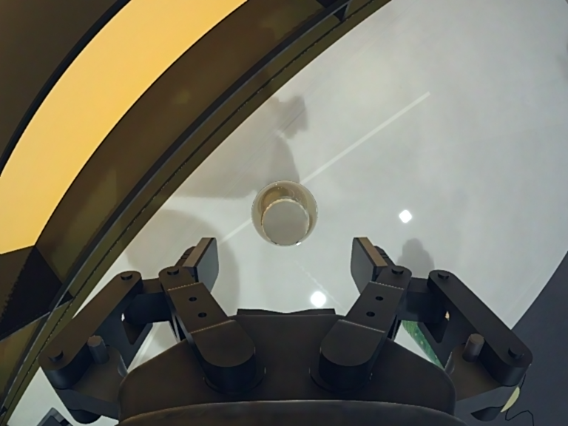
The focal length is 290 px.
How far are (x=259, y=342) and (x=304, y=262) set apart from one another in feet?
1.021

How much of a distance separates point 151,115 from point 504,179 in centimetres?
53.8

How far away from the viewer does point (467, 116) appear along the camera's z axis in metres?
0.363

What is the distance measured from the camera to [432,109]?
14.28 inches

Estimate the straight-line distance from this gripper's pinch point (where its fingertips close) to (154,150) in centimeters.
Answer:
29.6

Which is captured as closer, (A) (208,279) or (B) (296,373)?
(B) (296,373)

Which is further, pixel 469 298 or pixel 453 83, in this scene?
pixel 453 83

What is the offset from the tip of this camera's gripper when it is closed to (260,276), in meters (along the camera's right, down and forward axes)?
(-0.031, 0.062, 0.228)

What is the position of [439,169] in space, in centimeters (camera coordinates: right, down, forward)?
(21.9, -6.1, 37.0)

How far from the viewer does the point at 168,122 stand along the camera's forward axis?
364mm

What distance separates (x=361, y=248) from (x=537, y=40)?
2.021 ft

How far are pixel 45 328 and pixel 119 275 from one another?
51.9cm

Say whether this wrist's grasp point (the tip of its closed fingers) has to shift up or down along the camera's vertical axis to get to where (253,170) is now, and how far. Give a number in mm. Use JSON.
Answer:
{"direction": "up", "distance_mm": 76}

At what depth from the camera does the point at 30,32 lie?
3.63 inches

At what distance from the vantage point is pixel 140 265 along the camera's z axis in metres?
0.381

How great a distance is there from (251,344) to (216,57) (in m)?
0.391

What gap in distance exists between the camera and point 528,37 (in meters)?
0.347

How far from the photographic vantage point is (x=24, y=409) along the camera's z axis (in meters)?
0.418

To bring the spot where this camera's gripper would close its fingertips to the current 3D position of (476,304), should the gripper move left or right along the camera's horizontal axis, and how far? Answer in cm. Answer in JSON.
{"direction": "right", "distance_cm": 6.5}

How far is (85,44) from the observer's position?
0.097 m

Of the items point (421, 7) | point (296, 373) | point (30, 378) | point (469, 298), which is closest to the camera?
point (296, 373)

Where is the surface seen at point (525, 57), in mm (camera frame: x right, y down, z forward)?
(440, -284, 351)

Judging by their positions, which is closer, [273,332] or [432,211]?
[273,332]

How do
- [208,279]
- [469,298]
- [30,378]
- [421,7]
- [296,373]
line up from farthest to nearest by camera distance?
[30,378]
[421,7]
[208,279]
[469,298]
[296,373]

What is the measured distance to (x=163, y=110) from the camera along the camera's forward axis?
14.25 inches

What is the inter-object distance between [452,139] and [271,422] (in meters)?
0.440

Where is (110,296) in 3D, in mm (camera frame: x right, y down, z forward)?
(-61, 29, 87)
